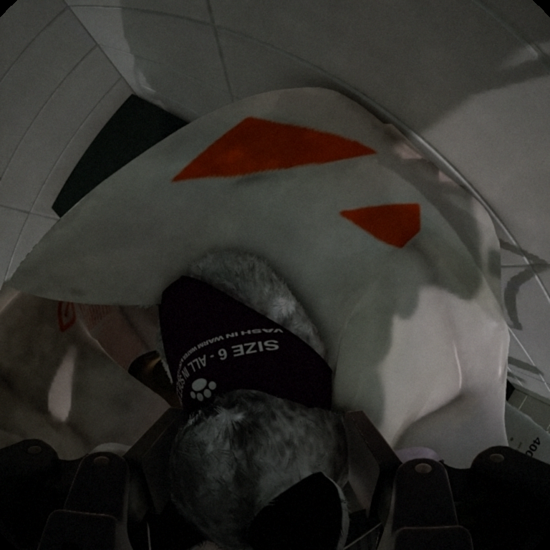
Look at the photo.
Prompt: Depth order question: does pixel x=292, y=377 come after pixel x=160, y=124 going away from the camera?
Response: no

Prompt: Camera-wise, pixel x=470, y=133 or pixel x=258, y=46, which is closer? Reply in plain English.
Response: Of the two, pixel x=470, y=133 and pixel x=258, y=46, the one nearest the camera is pixel x=470, y=133.

Prompt: How far into the scene is pixel x=100, y=281, counting from the camera? Reply in plain English.
Response: Pixel x=100, y=281 is at a depth of 9 cm.

